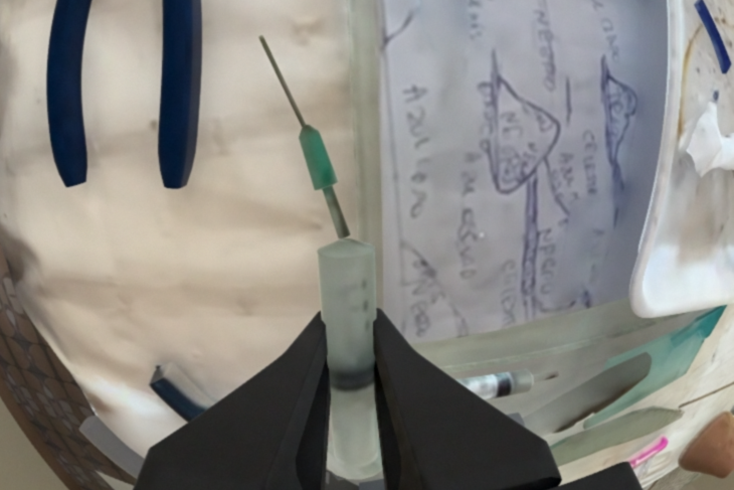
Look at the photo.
The white tissue is at a depth of 0.099m.
Pointing the fingers straight at the white tissue calls for a shift of 0.154m right and 0.059m up.
Seen from the gripper's frame, the fingertips reach the blue handled nippers located at (180, 1) by moving 0.051m left, 0.101m up and 0.015m forward.
